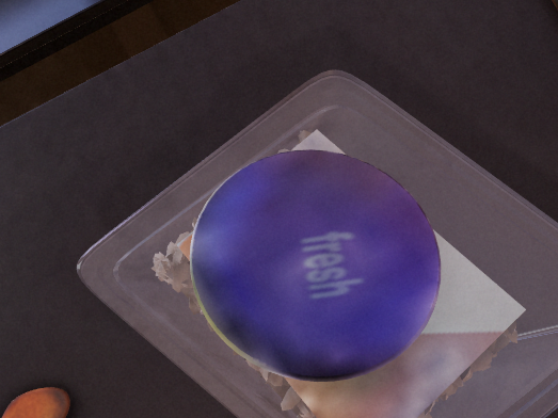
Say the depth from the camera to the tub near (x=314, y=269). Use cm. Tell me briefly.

Close to 39.2 centimeters.

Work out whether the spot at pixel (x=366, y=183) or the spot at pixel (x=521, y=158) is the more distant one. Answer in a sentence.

I'd go with the spot at pixel (x=521, y=158).

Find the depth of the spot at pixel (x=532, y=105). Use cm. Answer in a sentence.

I'd estimate 53.4 centimeters.

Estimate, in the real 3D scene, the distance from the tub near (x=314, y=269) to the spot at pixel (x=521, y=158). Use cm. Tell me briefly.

Approximately 18.3 centimeters.

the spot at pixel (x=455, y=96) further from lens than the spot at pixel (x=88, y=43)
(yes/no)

no

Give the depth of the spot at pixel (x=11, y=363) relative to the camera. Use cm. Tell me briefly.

51.3 centimeters.

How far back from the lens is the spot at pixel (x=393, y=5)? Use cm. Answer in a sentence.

It's about 55.0 centimeters away.

